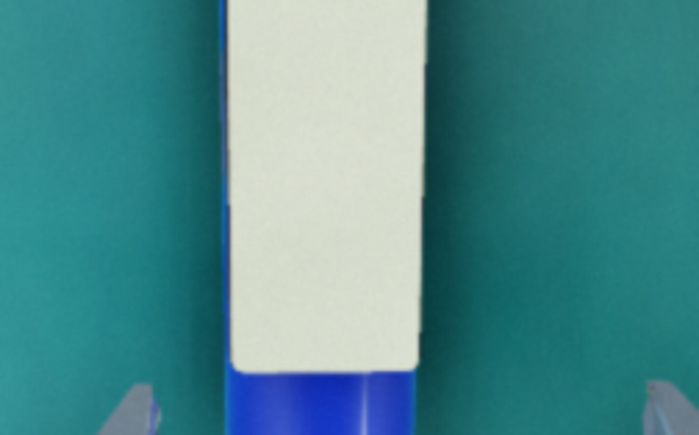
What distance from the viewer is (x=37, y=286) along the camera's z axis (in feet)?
0.474

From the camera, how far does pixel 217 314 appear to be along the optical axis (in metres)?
0.146

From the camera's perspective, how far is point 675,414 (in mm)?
114

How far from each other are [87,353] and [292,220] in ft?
0.117

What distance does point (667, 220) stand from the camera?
0.480ft

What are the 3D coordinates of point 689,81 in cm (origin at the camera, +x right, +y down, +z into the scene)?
(3.2, -1.3, 14.3)

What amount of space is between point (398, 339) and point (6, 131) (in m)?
0.044

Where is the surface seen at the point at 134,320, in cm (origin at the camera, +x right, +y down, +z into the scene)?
(-2.1, 1.0, 14.6)

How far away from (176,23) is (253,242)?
0.090 feet

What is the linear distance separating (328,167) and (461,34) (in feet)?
0.088

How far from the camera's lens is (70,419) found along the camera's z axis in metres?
0.149

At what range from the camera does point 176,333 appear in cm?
14.7

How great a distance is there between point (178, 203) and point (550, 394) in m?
0.042

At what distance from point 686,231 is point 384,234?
0.039 m

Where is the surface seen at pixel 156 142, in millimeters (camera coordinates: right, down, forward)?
(-18, -7, 141)

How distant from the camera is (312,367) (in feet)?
0.410

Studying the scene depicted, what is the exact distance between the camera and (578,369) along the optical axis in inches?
5.91

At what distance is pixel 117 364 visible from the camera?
5.80 inches
